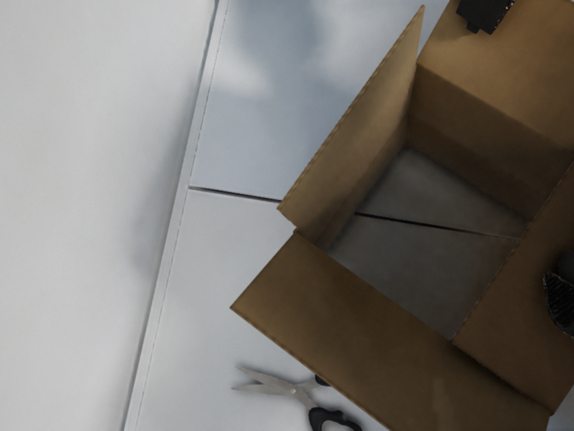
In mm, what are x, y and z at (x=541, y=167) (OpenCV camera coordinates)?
(185, -35, 403)

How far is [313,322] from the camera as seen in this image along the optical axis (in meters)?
0.327

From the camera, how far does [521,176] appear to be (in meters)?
0.442

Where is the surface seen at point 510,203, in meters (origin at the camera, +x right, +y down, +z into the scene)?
(0.205, -0.011, 0.506)

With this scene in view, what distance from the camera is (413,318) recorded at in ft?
1.150

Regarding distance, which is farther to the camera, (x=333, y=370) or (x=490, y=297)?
(x=490, y=297)

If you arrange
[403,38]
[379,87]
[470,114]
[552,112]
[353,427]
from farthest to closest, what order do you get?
[353,427]
[470,114]
[552,112]
[379,87]
[403,38]

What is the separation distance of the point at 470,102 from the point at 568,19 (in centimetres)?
7.8

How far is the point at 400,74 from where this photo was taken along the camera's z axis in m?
0.356

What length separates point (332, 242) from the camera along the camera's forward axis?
52.9 cm

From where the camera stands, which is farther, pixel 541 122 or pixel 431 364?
pixel 541 122

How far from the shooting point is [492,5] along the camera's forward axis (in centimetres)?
31.6

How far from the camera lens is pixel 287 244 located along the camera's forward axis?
1.193 feet

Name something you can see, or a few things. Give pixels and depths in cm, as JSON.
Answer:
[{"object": "black handled scissors", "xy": [315, 419], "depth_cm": 49.9}]

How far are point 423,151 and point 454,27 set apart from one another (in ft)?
0.594

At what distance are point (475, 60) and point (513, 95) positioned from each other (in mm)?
34

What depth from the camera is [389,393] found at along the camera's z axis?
0.309 meters

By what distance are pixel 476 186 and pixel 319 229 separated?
0.575 feet
